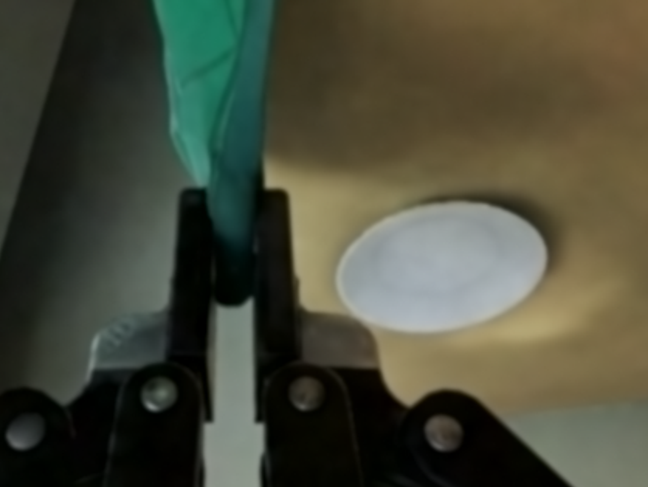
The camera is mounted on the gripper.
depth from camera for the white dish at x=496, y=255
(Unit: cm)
The camera is separated from the white dish at x=496, y=255 by 36.9 centimeters.
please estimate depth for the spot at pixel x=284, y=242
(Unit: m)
The z-distance from the camera to the spot at pixel x=284, y=242 is 0.132 meters.
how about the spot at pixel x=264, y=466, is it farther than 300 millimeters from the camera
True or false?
False.
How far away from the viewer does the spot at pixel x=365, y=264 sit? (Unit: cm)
The camera sees the spot at pixel x=365, y=264 at a depth of 36.3 centimeters.
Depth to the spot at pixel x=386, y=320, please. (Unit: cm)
The camera sees the spot at pixel x=386, y=320 at a depth of 38.8 centimeters.
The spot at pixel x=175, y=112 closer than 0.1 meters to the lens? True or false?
False.
